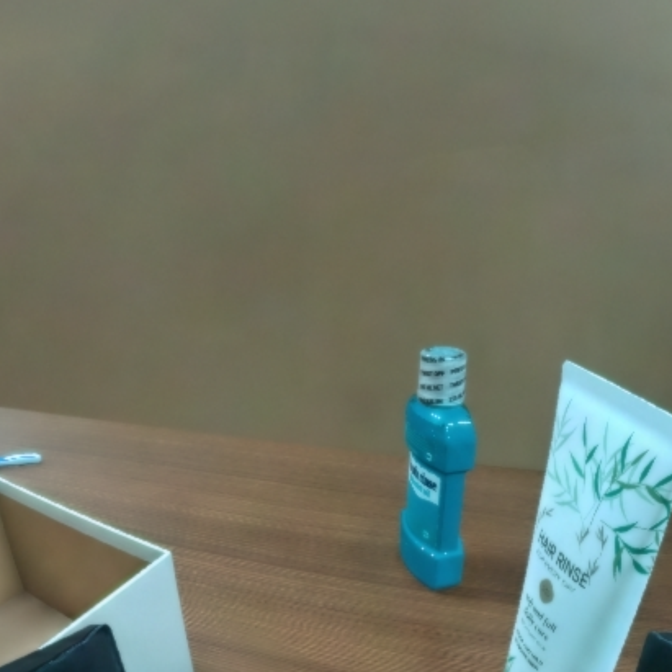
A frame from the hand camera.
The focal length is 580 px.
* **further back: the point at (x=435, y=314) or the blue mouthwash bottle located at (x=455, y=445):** The point at (x=435, y=314)
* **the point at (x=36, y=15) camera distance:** 63.3 cm
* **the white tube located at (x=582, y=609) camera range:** 18.3 cm
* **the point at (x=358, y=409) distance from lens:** 62.6 cm
